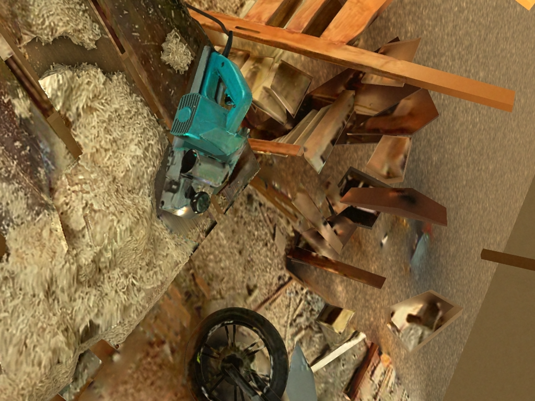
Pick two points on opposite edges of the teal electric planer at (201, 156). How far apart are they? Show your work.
True size ≈ 35.3 cm
Endpoints: (183, 217), (232, 61)
Size in pixels = sqrt((232 - 183)^2 + (217 - 61)^2) = 164 px
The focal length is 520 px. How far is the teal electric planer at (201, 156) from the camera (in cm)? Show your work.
Distance from the camera = focal length * true size / size in pixels = 520 * 35.3 / 164 = 111.9 cm
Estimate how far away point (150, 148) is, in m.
1.054
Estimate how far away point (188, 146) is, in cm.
112.4
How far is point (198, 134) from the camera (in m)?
1.044
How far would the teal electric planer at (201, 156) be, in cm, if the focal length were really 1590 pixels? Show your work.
Distance from the camera = focal length * true size / size in pixels = 1590 * 35.3 / 164 = 342.2 cm
